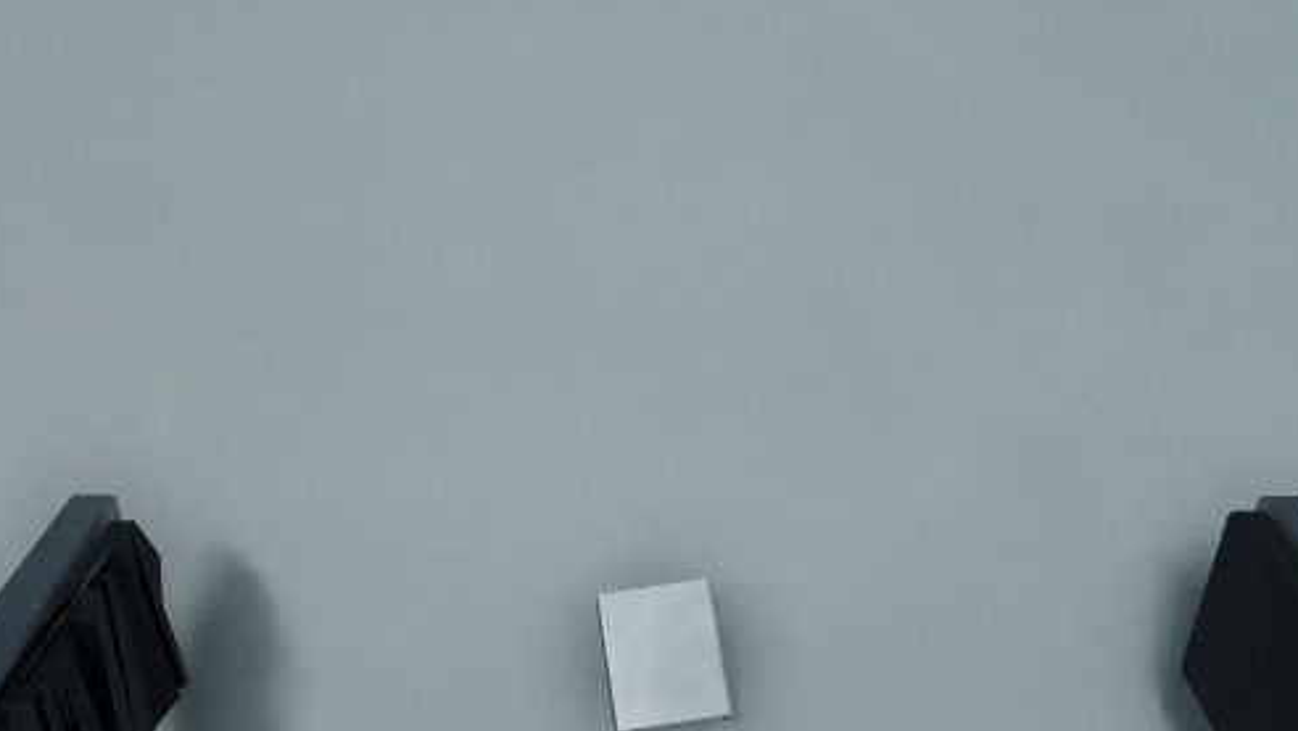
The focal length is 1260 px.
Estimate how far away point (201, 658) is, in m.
0.134
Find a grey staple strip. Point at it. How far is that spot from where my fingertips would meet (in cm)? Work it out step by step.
Where the fingertips would meet: pixel (684, 590), depth ≈ 11.7 cm
Grey staple strip: pixel (650, 690), depth ≈ 12.7 cm
Forward = object depth - fingertip depth = 12.7 - 11.7 = 1.0 cm
Right of the fingertips ≈ -0.3 cm
Down from the fingertips ≈ 1.1 cm
Straight-line distance = sqrt(forward^2 + right^2 + down^2) = sqrt(1.0^2 + (-0.3)^2 + 1.1^2) = 1.5 cm
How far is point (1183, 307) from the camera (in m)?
0.146
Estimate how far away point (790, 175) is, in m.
0.151
